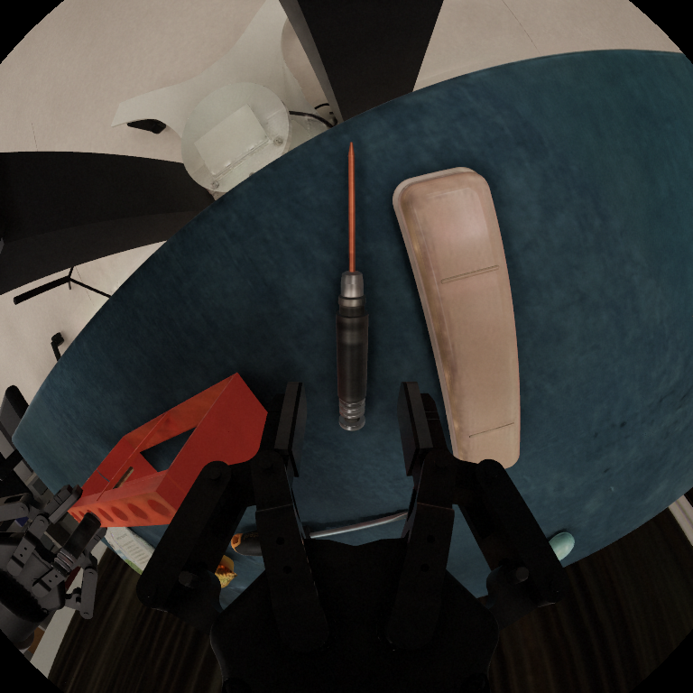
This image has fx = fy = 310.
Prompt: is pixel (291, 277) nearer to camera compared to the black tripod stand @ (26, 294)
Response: Yep

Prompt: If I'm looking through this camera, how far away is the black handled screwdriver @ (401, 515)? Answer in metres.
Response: The camera is 0.236 meters from the black handled screwdriver @ (401, 515).

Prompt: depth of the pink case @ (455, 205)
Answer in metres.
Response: Its depth is about 0.120 meters.

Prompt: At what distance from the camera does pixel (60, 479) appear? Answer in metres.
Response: About 0.332 meters from the camera.

